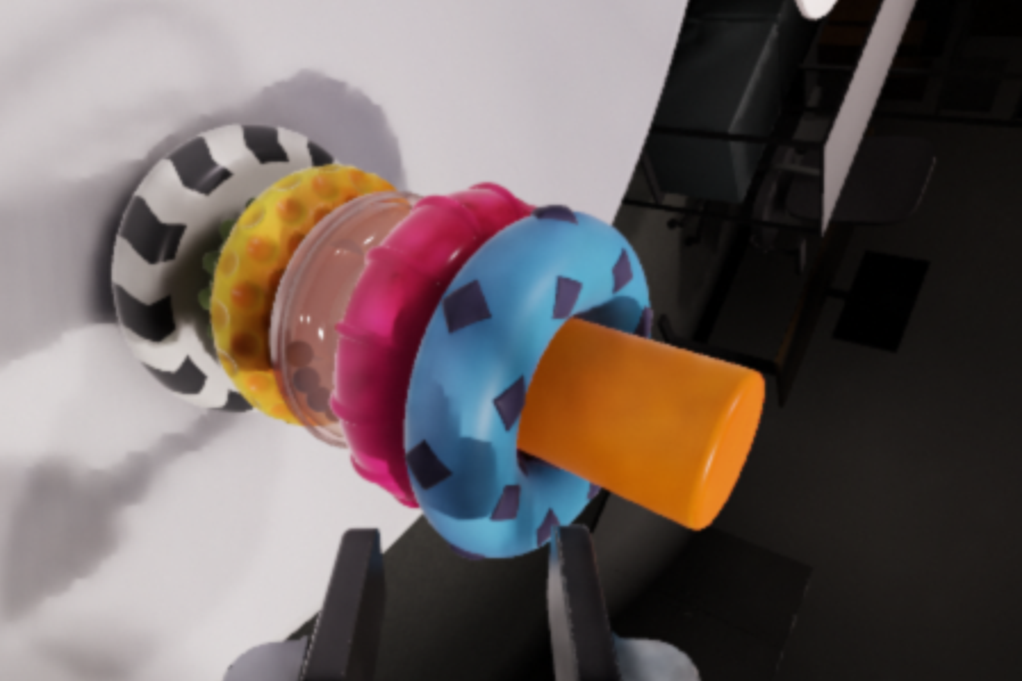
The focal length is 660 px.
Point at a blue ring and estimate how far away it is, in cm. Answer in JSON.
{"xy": [517, 294], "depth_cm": 14.3}
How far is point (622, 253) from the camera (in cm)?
16.9
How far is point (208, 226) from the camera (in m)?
0.210
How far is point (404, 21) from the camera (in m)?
0.283
